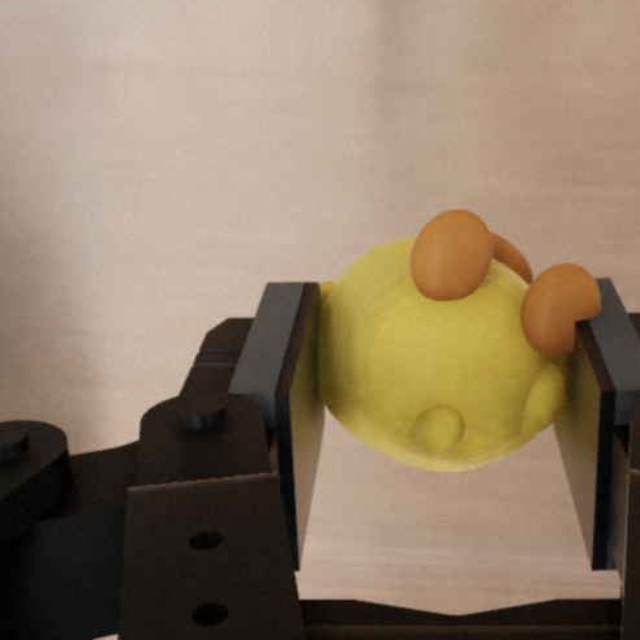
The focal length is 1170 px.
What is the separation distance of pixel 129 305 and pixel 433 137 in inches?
3.75

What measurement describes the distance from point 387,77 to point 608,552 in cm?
18.7

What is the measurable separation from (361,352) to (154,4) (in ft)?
0.587

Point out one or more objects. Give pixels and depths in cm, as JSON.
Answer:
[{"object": "small yellow toy", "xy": [464, 365], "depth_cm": 13.6}]

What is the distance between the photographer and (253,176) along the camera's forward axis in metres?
0.306

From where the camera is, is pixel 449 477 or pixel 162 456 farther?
pixel 449 477

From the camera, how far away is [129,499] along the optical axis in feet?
0.305

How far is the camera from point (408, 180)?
302 mm

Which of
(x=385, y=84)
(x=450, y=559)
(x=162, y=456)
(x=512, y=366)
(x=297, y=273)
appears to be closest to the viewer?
(x=162, y=456)

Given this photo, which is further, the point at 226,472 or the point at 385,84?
the point at 385,84

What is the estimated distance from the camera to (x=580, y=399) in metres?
0.134

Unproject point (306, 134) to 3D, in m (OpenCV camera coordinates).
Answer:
(-0.003, -0.048, 0.300)

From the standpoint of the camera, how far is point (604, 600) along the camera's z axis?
8.9cm

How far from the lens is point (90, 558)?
0.112 metres

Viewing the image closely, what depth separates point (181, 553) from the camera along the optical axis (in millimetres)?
86

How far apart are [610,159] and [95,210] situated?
5.34 inches

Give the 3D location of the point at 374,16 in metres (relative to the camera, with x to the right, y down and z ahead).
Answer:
(0.014, -0.075, 0.287)

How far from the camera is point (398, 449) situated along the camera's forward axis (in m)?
0.148
